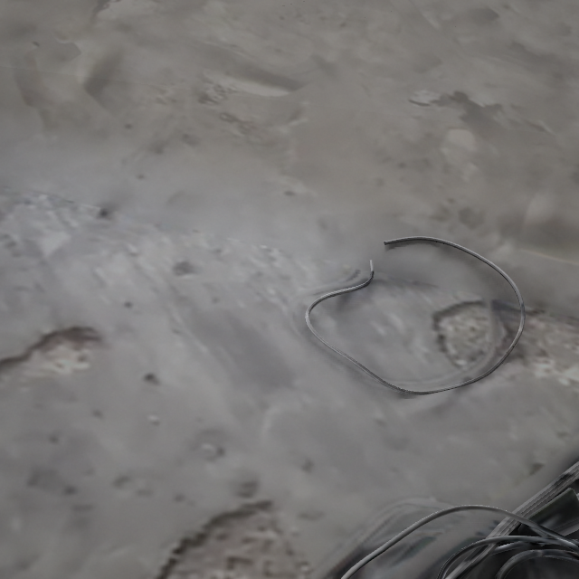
Determine whether point (477, 184) is located at a distance greater than 87 centimeters from the camera. True or false? False
Determine whether point (123, 301) is located at a distance greater than 110 centimeters from the camera. True or false? False
Determine whether point (38, 317) is located at a distance greater than 89 centimeters from the camera. True or false? False
